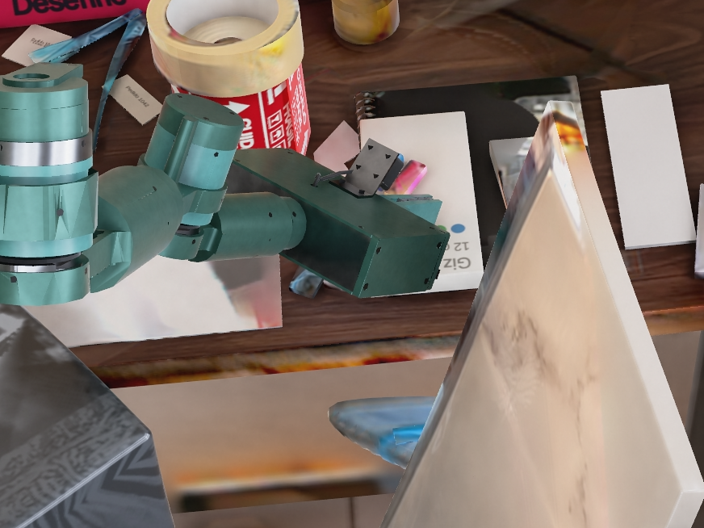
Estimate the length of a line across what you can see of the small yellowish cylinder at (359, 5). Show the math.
Physical size ≈ 5.2 cm
Endpoints: (332, 8), (397, 2)
Size in the image = √((397 − 332)² + (8 − 2)²) = 65 px
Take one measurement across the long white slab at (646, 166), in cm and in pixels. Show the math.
Physical size ≈ 5.3 cm
Endpoints: (612, 172), (682, 161)
Size in the image = √((682 − 612)² + (172 − 161)²) = 71 px
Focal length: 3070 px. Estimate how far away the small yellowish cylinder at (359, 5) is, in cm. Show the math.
Distance = focal length × physical size / size in the image = 3070 × 5.2 / 65 = 245.6 cm
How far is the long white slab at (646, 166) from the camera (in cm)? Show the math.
Distance = focal length × physical size / size in the image = 3070 × 5.3 / 71 = 229.2 cm
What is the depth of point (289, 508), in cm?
323.7
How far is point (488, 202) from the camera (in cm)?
226.6
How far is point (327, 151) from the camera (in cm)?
235.1
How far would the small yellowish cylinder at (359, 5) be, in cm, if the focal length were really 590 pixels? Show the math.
Distance = focal length × physical size / size in the image = 590 × 5.2 / 65 = 47.2 cm
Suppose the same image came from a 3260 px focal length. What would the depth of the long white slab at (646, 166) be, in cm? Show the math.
Distance = focal length × physical size / size in the image = 3260 × 5.3 / 71 = 243.4 cm
